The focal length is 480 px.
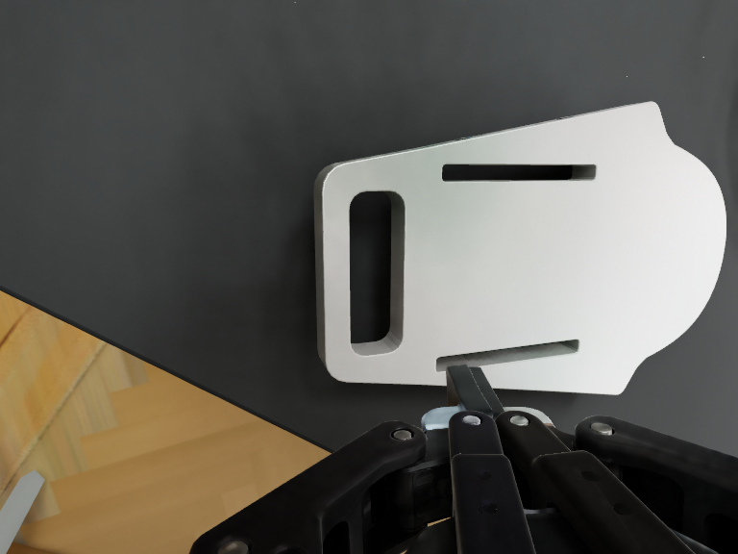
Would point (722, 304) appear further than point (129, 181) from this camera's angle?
Yes

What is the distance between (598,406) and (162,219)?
34.8 cm

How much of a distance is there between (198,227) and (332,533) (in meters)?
0.200

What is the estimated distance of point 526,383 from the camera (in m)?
0.301

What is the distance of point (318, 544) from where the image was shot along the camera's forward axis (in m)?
0.082

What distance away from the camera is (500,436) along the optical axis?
0.119 meters

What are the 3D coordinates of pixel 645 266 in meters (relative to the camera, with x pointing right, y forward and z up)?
(0.178, 0.311, 0.007)

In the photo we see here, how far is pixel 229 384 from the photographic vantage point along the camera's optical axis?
289 millimetres

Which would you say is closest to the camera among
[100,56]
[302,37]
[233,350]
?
[100,56]

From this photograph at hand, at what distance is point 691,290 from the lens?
1.079ft

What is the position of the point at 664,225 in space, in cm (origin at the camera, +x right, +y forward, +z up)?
(18.9, 30.9, 3.3)

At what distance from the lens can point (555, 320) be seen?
298 mm

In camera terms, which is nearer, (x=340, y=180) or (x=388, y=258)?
(x=340, y=180)

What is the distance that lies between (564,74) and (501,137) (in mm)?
98

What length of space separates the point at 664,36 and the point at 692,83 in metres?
0.043

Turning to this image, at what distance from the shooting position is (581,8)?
0.310 meters

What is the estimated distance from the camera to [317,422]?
312 mm
